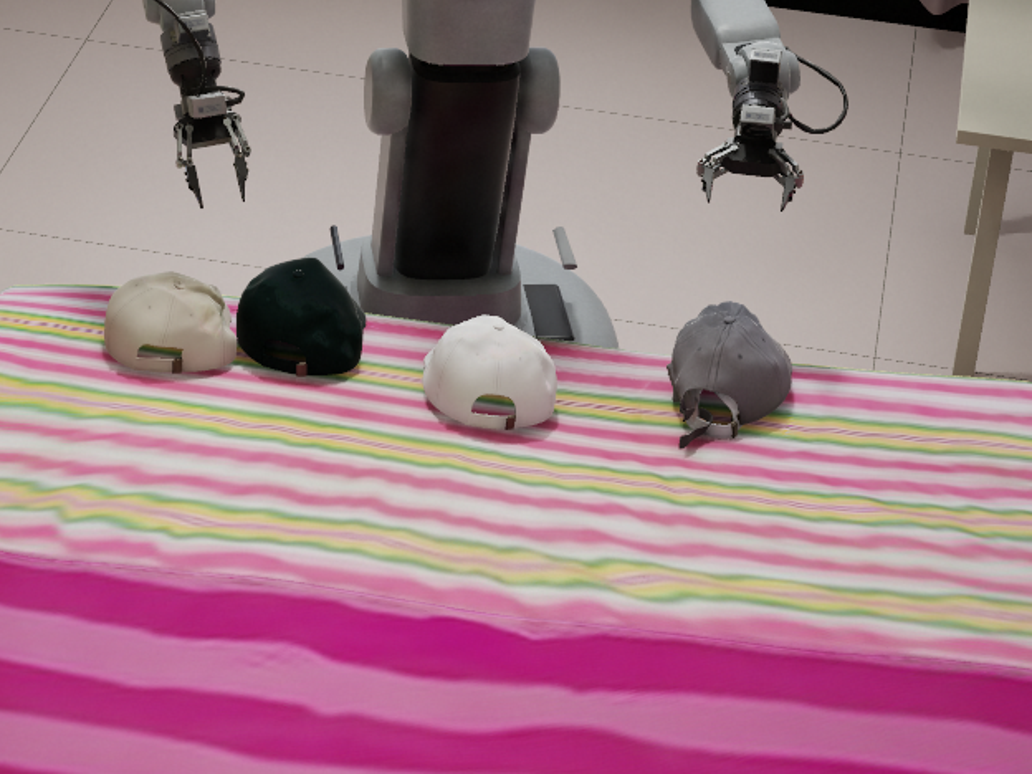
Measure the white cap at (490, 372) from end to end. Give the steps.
Real size ~ 18.1 cm
Edge pixels: (425, 367), (556, 377)
Apparent size = sqrt((556 - 425)**2 + (377 - 367)**2) = 131 px
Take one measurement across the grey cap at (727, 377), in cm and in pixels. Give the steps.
Real size ~ 16.1 cm
Edge pixels: (684, 325), (761, 418)
Apparent size = sqrt((761 - 684)**2 + (418 - 325)**2) = 121 px
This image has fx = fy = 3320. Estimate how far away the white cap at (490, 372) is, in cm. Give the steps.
Distance from the camera = focal length * real size / apparent size = 3320 * 18.1 / 131 = 458.7 cm
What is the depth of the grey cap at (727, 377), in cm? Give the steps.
Distance from the camera = focal length * real size / apparent size = 3320 * 16.1 / 121 = 441.8 cm
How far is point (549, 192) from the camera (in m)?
6.099
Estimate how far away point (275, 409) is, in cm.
439.2
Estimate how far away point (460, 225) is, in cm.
495.3
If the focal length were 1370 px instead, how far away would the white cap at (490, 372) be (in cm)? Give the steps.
Distance from the camera = focal length * real size / apparent size = 1370 * 18.1 / 131 = 189.3 cm
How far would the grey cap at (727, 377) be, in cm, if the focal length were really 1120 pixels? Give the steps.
Distance from the camera = focal length * real size / apparent size = 1120 * 16.1 / 121 = 149.0 cm
